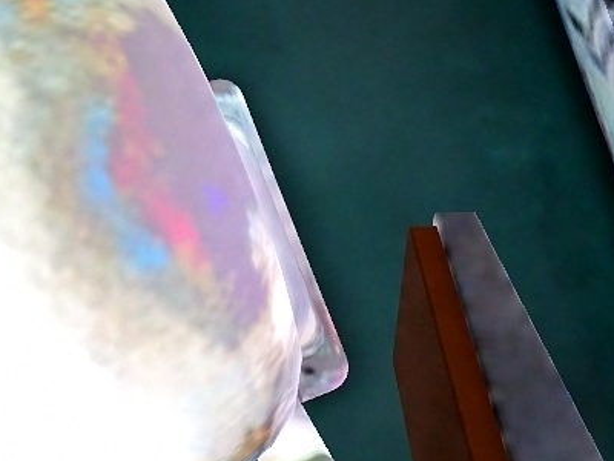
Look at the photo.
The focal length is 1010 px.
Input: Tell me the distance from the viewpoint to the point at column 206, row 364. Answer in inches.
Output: About 5.6 inches.
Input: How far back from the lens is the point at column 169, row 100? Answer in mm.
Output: 141 millimetres, roughly.
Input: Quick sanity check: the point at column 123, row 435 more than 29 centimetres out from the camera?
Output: no
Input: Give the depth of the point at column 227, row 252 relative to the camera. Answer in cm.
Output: I'd estimate 14.2 centimetres.
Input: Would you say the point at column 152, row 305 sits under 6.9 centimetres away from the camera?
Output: no
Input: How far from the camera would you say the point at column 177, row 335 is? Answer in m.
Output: It's about 0.138 metres away.
